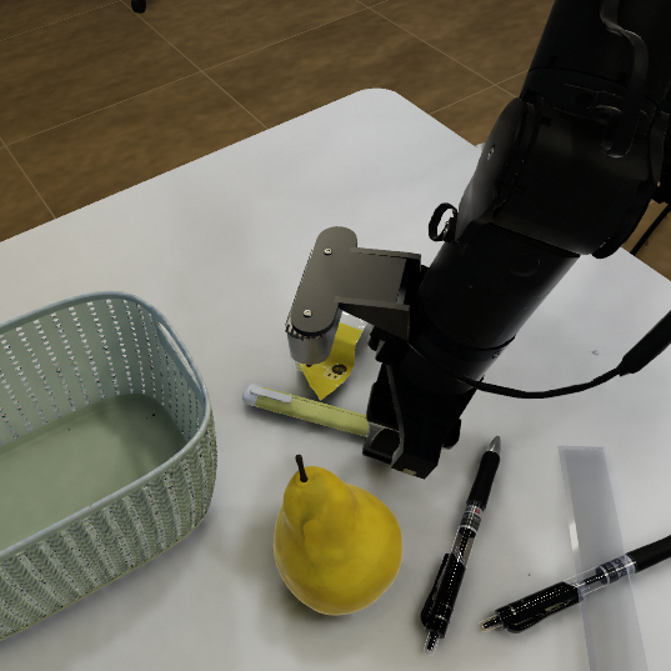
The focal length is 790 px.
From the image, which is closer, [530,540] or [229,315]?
[530,540]

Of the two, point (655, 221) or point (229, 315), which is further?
point (655, 221)

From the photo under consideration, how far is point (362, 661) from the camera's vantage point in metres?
0.425

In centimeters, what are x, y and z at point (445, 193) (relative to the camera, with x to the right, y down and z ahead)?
(9.5, -12.4, 69.3)

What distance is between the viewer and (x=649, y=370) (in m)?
0.549

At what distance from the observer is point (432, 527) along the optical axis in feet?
1.563

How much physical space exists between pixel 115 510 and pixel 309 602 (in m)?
0.114

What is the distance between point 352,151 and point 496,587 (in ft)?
1.432

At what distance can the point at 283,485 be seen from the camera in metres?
0.502

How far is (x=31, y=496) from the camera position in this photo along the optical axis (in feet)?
1.649

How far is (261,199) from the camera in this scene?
70.2cm

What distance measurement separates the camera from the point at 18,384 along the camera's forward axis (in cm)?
50.8

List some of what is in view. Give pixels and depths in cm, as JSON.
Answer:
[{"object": "clear ruler", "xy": [619, 629], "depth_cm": 41.2}, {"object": "yellow pear", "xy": [320, 516], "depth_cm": 40.0}, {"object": "green basket", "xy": [121, 494], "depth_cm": 39.4}, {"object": "yellow knife", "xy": [308, 411], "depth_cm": 52.8}, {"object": "black pen", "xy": [437, 626], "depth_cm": 42.4}]

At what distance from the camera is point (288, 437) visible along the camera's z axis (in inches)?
20.74

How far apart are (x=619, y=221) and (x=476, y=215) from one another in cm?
5.8

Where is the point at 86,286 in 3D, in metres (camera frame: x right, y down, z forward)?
(-0.201, -0.039, 0.638)

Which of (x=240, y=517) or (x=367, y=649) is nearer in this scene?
(x=367, y=649)

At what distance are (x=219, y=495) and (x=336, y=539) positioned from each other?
12.0 centimetres
